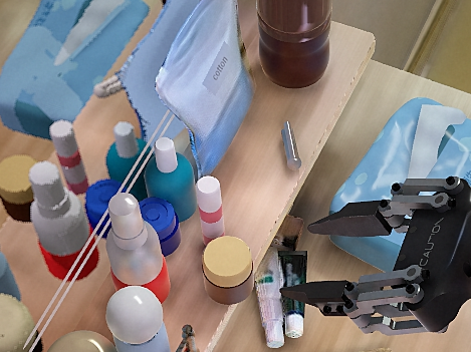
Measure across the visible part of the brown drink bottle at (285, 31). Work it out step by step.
Physical size ≈ 5.3 cm
Edge pixels: (259, 31), (330, 31)
Size in the image = 330 - 259 = 71 px
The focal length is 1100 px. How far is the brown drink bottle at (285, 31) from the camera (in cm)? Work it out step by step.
Depth = focal length · physical size / size in the image = 1100 · 5.3 / 71 = 82.1 cm
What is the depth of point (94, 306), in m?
0.768
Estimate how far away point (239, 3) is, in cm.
82.9
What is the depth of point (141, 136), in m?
0.744
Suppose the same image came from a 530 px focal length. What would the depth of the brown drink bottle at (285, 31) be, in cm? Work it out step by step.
Depth = focal length · physical size / size in the image = 530 · 5.3 / 71 = 39.6 cm
